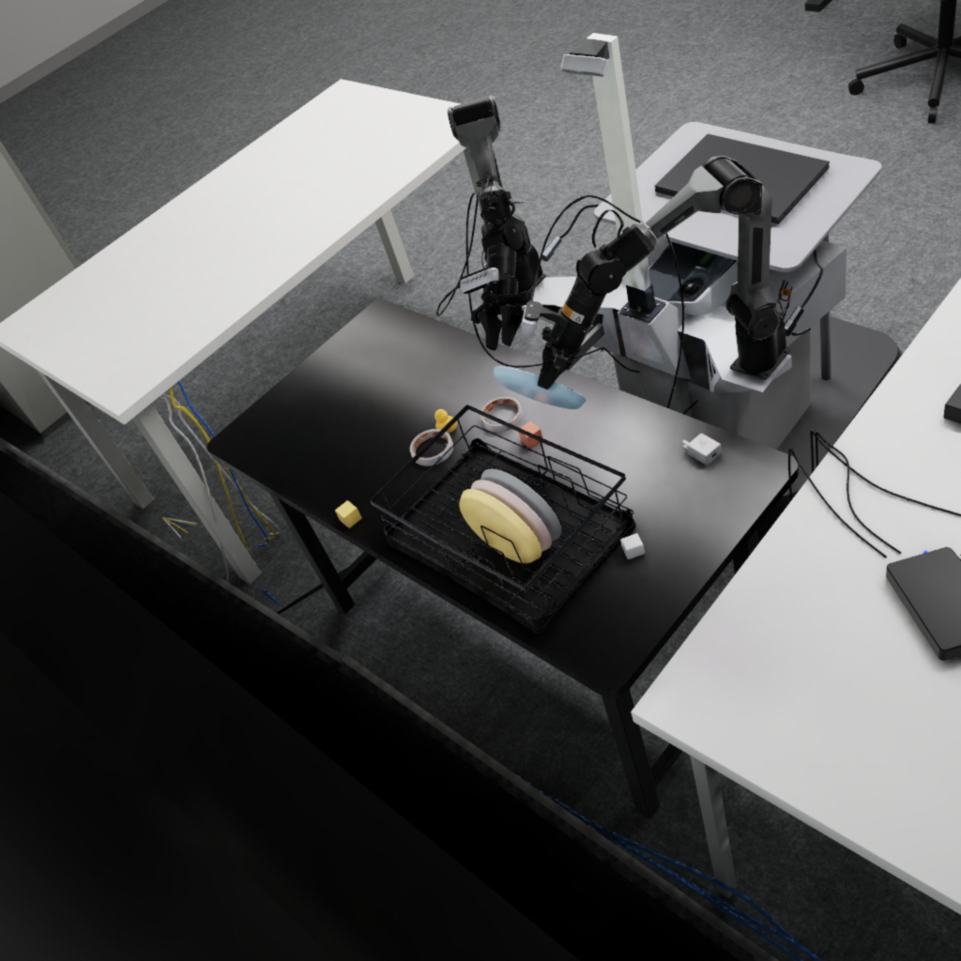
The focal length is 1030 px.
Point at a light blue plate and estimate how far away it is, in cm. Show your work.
Position in the image: (526, 388)
Edge pixels: (493, 371), (582, 405)
Apparent span = √((582 - 493)² + (405 - 371)²) = 95 px
Actual span ≈ 17.5 cm
Distance = focal length × actual span / apparent span = 1030 × 17.5 / 95 = 189.7 cm
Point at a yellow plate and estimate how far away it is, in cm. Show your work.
Position in the image: (479, 504)
Edge pixels: (460, 497), (540, 557)
Apparent span = √((540 - 460)² + (557 - 497)²) = 100 px
Actual span ≈ 17.9 cm
Distance = focal length × actual span / apparent span = 1030 × 17.9 / 100 = 184.4 cm
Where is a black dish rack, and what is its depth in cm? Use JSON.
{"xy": [562, 566], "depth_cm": 190.0}
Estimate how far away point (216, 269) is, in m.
2.768
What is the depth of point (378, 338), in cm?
252.4
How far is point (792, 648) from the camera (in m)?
1.586
